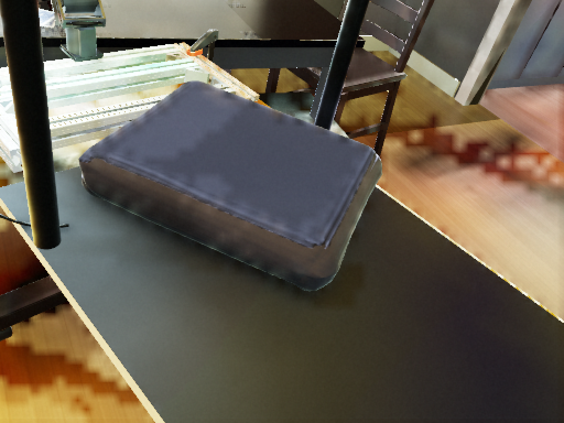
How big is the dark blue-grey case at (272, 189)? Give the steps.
True size: about 39.6 cm
Edges: (126, 124), (355, 226)
Apparent size = sqrt((355 - 126)^2 + (226 - 124)^2) = 251 px
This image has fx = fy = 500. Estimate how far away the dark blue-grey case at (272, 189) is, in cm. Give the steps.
Distance from the camera = focal length * true size / apparent size = 500 * 39.6 / 251 = 78.9 cm
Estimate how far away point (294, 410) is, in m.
0.586
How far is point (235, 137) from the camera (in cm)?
84.4
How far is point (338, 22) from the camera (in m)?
1.655
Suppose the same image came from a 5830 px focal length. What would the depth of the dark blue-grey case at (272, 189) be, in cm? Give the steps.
Distance from the camera = focal length * true size / apparent size = 5830 * 39.6 / 251 = 919.8 cm
